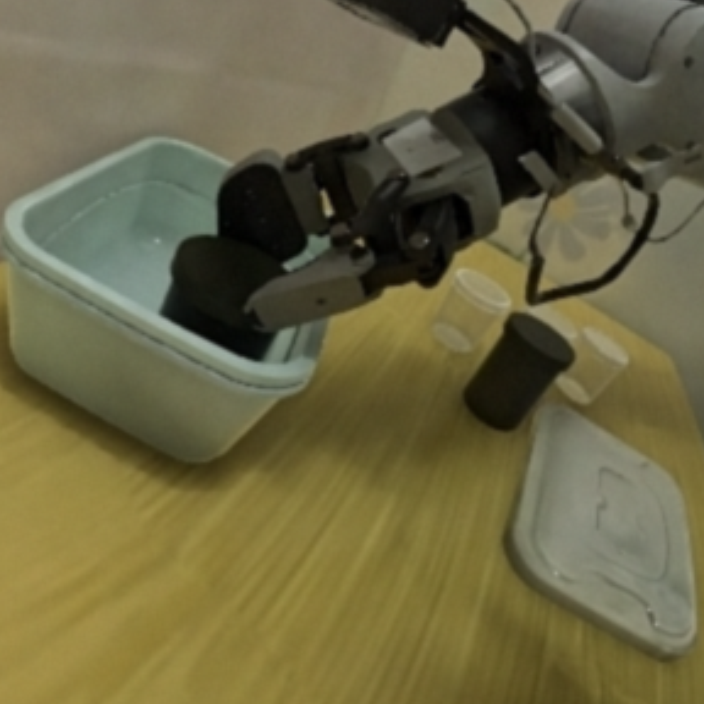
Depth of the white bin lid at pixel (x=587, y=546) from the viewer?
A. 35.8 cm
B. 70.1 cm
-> A. 35.8 cm
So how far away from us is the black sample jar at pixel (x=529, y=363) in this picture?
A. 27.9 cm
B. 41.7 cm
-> B. 41.7 cm
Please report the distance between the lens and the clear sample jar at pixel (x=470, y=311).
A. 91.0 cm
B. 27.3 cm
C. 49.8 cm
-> C. 49.8 cm
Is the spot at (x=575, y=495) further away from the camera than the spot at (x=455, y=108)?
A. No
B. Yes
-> B. Yes
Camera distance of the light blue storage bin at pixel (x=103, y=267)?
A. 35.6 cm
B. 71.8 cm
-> A. 35.6 cm
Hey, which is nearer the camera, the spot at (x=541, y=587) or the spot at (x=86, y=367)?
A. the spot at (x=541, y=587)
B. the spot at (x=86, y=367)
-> B. the spot at (x=86, y=367)
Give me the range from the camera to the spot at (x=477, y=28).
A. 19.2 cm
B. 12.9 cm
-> A. 19.2 cm
